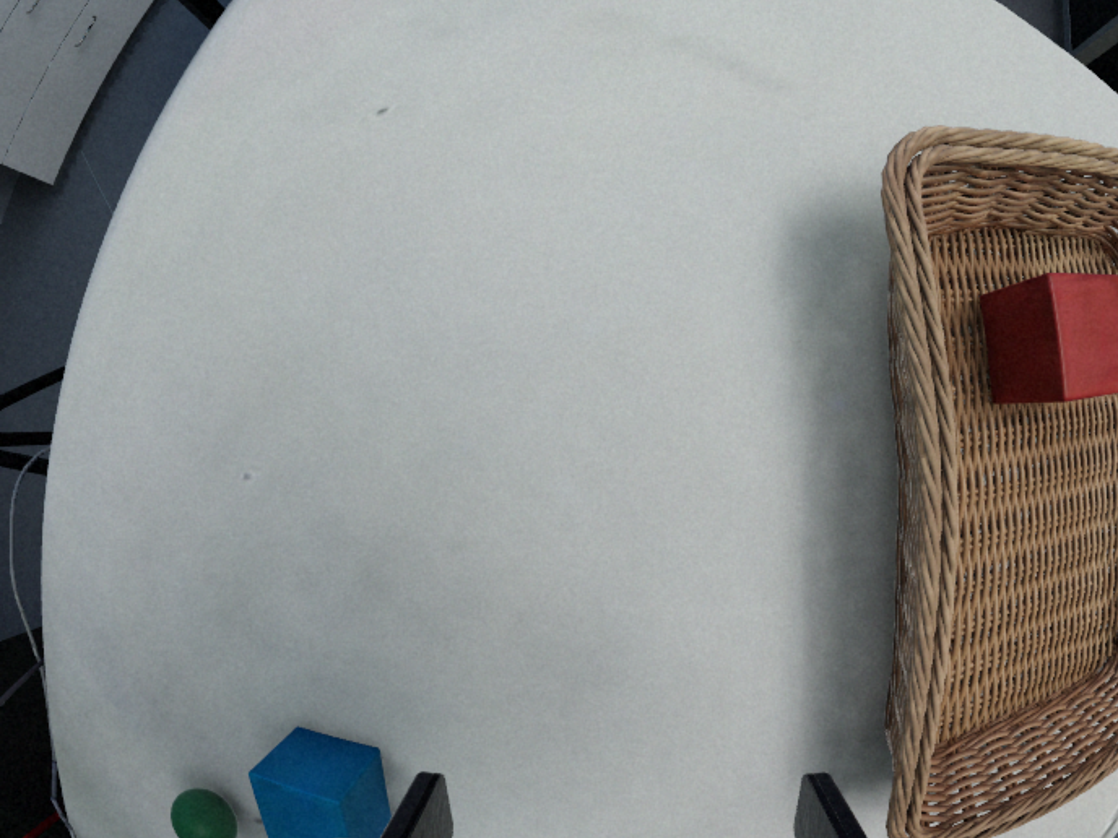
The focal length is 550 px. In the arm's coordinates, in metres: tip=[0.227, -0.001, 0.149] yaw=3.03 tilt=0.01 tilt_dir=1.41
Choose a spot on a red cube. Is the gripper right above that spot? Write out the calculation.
Red cube: at (1074, 320)
Going straight down, the gripper lands at: (623, 641)
Error right in the image ~ 0.173 m
Error up in the image ~ 0.131 m
Image right, in the arm's axes = (cos(yaw), sin(yaw)) = (cos(3.03), sin(3.03)) = (-0.994, 0.111)
Image up, in the arm's axes = (-sin(yaw), cos(yaw)) = (-0.111, -0.994)
Move = error right * image right + error up * image up = 0.173 * (-0.994, 0.111) + 0.131 * (-0.111, -0.994) = (-0.187, -0.111) m
New position = tip + move = (0.227, -0.001) + (-0.187, -0.111) = (0.040, -0.112) m
Distance to move = sqrt((-0.187)**2 + (-0.111)**2) = 0.217 m
Lined up (within 0.02 m)? 0.217 >= 0.02, so no
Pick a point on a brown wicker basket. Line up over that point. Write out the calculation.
Brown wicker basket: at (1039, 486)
Going straight down, the gripper lands at: (623, 641)
Error right in the image ~ 0.199 m
Error up in the image ~ 0.061 m
Image right, in the arm's axes = (cos(yaw), sin(yaw)) = (cos(3.03), sin(3.03)) = (-0.994, 0.111)
Image up, in the arm's axes = (-sin(yaw), cos(yaw)) = (-0.111, -0.994)
Move = error right * image right + error up * image up = 0.199 * (-0.994, 0.111) + 0.061 * (-0.111, -0.994) = (-0.205, -0.039) m
New position = tip + move = (0.227, -0.001) + (-0.205, -0.039) = (0.022, -0.040) m
Distance to move = sqrt((-0.205)**2 + (-0.039)**2) = 0.209 m
Lined up to begin with (within 0.02 m)? 0.209 >= 0.02, so no
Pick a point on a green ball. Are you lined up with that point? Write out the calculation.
Green ball: at (210, 814)
Going straight down, the gripper lands at: (623, 641)
Error right in the image ~ -0.234 m
Error up in the image ~ -0.136 m
Image right, in the arm's axes = (cos(yaw), sin(yaw)) = (cos(3.03), sin(3.03)) = (-0.994, 0.111)
Image up, in the arm's axes = (-sin(yaw), cos(yaw)) = (-0.111, -0.994)
Move = error right * image right + error up * image up = -0.234 * (-0.994, 0.111) + (-0.136) * (-0.111, -0.994) = (0.248, 0.109) m
New position = tip + move = (0.227, -0.001) + (0.248, 0.109) = (0.475, 0.108) m
Distance to move = sqrt(0.248**2 + 0.109**2) = 0.271 m
Lined up (within 0.02 m)? 0.271 >= 0.02, so no
